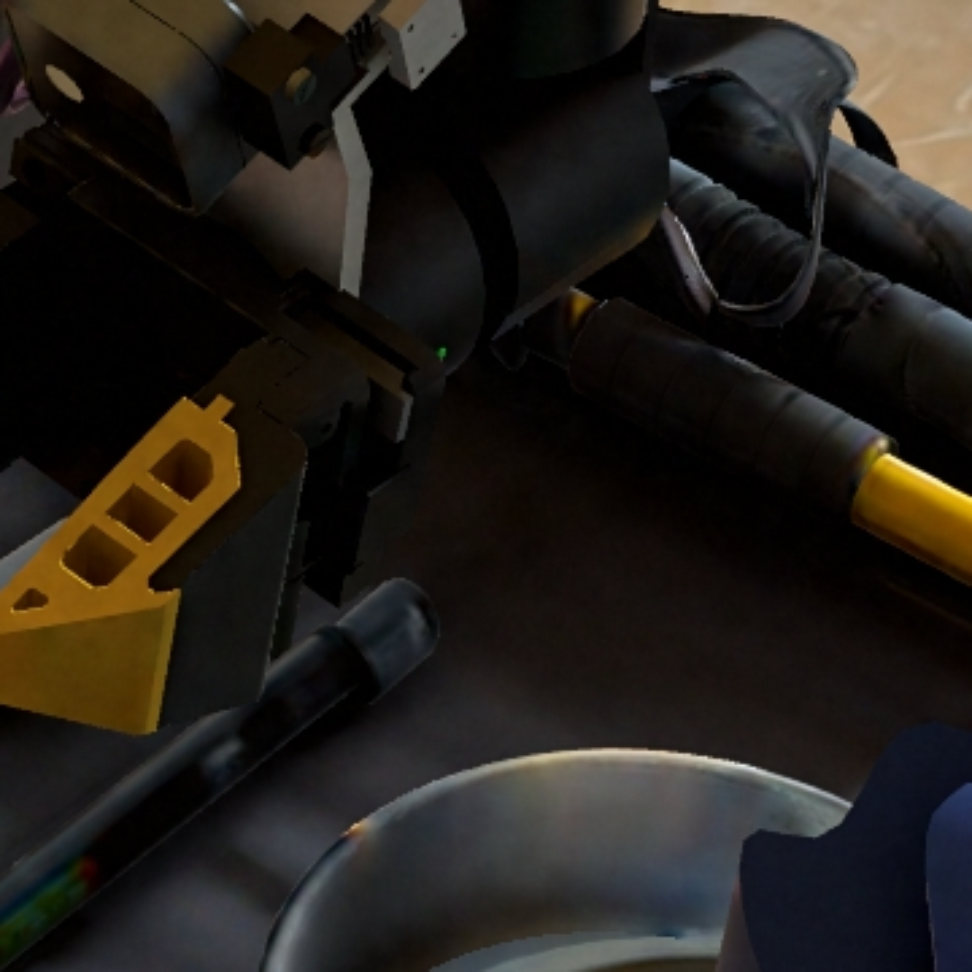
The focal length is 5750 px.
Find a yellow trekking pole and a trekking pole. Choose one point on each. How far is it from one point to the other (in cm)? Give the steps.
Yellow trekking pole: pixel (876, 498), depth ≈ 126.6 cm
Trekking pole: pixel (935, 352), depth ≈ 129.6 cm
Gap in the image plane ≈ 3.9 cm
Depth gap = 129.6 - 126.6 = 3.0 cm
Total distance = √(gap in the image plane² + depth gap²) = √(3.9² + 3.0²) = 4.9 cm
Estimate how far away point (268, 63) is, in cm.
99.2
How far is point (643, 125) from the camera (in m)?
1.115
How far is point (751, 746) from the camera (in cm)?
123.9
